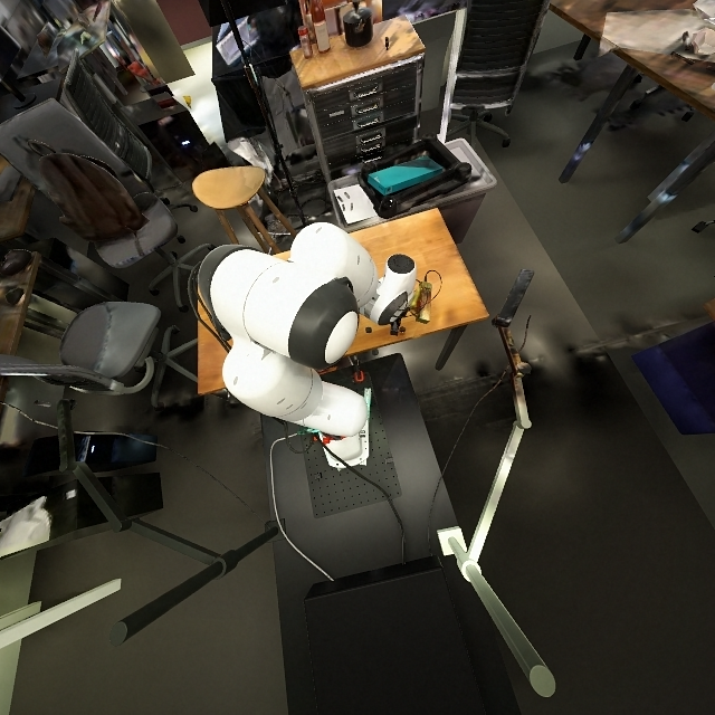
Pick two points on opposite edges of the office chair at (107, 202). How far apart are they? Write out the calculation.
Real size ≈ 57.0 cm
Edges: (77, 235), (136, 173)
Size in pixels = √((136 − 77)² + (235 − 173)²) = 86 px
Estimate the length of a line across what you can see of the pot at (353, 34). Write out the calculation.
Real size ≈ 15.9 cm
Edges: (345, 35), (373, 28)
Size in pixels = √((373 − 345)² + (35 − 28)²) = 29 px
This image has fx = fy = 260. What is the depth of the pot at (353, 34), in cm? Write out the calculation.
Distance from the camera = focal length × real size ÷ size in pixels = 260 × 15.9 ÷ 29 = 142.6 cm
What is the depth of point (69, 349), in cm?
146.4
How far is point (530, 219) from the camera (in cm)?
205.1
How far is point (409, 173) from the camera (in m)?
1.558
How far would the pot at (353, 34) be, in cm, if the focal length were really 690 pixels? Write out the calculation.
Distance from the camera = focal length × real size ÷ size in pixels = 690 × 15.9 ÷ 29 = 378.3 cm
